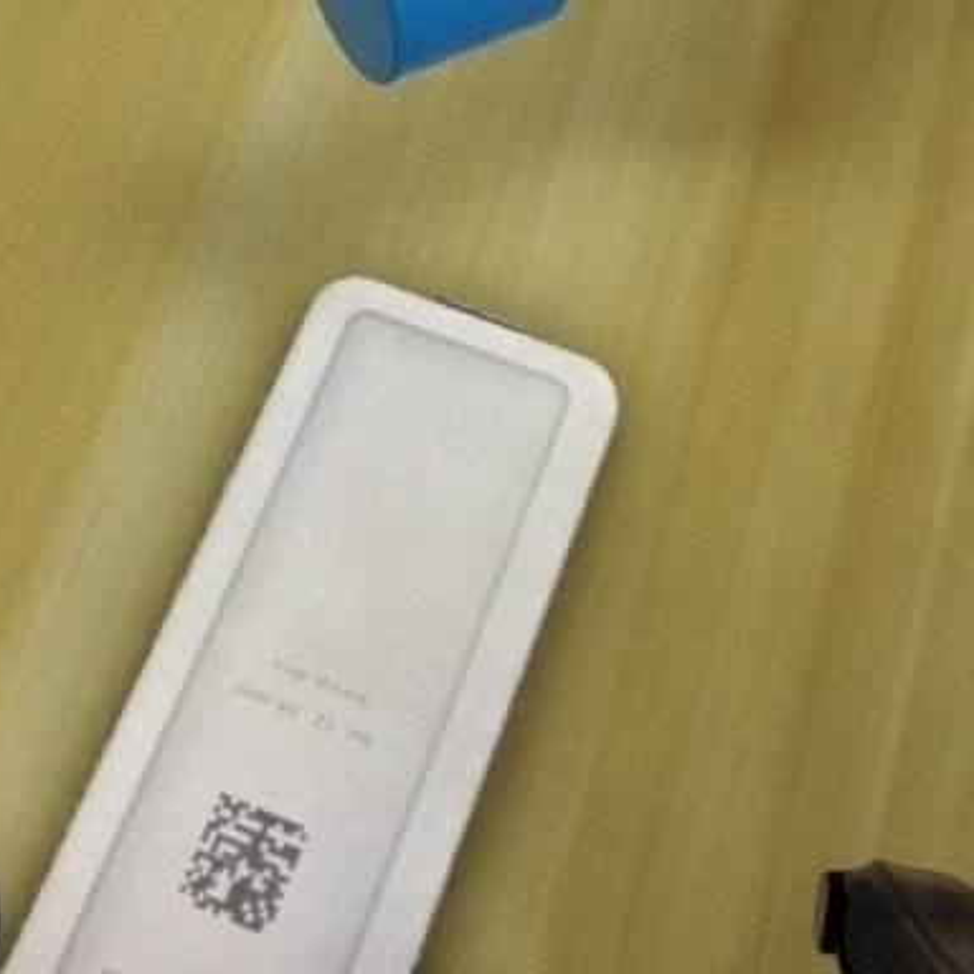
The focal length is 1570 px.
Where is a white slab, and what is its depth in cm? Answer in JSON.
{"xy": [445, 564], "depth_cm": 21.4}
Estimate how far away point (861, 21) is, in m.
0.263
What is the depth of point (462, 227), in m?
0.247
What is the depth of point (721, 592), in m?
0.226
